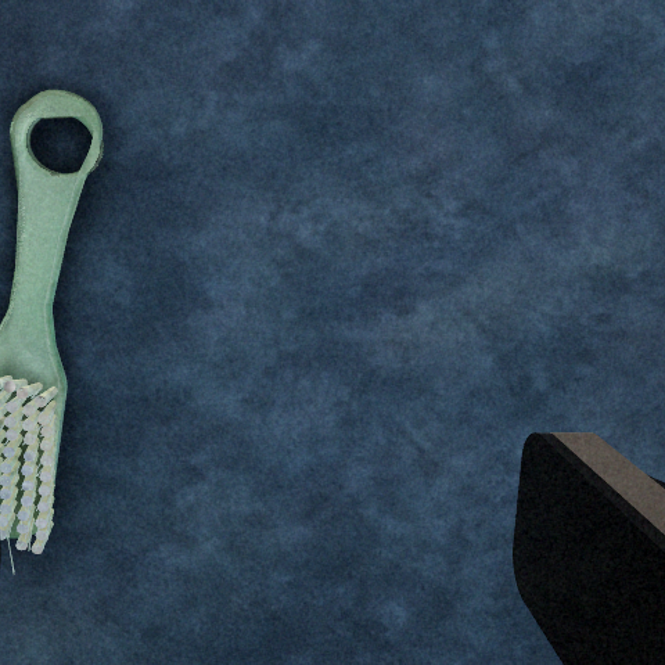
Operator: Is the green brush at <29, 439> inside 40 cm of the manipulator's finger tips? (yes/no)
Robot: Yes
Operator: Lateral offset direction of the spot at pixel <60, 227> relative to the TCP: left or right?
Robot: Left
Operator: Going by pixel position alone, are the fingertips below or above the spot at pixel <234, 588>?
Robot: Above
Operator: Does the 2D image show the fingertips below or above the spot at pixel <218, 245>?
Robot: Below
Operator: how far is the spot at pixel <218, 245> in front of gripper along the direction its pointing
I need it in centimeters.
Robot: 16.8 cm
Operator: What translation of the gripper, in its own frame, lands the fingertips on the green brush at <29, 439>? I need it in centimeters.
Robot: Left: 7.3 cm, then down: 5.1 cm, then forward: 14.6 cm
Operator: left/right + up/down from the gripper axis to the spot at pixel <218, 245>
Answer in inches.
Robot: Left: 0.4 in, then up: 0.4 in
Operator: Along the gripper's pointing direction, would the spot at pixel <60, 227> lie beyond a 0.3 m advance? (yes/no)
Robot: No
